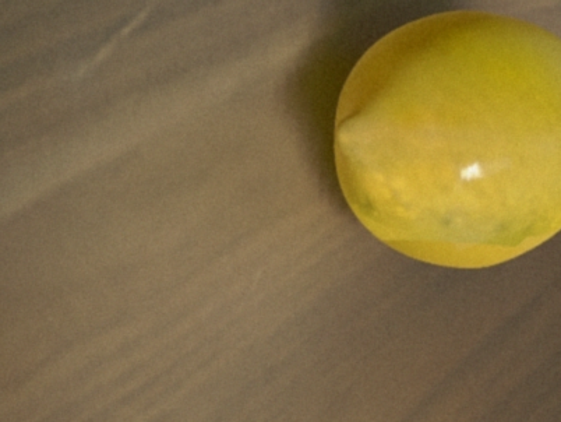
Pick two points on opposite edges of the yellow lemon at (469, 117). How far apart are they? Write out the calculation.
True size ~ 6.1 cm
Edges: (469, 11), (469, 267)
Apparent size = 267 - 11 = 256 px
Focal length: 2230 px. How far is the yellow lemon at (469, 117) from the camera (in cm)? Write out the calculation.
Depth = focal length * true size / apparent size = 2230 * 6.1 / 256 = 53.1 cm
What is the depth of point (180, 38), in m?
0.503
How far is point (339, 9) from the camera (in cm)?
55.2
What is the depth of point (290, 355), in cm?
53.8
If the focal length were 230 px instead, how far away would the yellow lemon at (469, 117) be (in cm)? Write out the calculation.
Depth = focal length * true size / apparent size = 230 * 6.1 / 256 = 5.5 cm
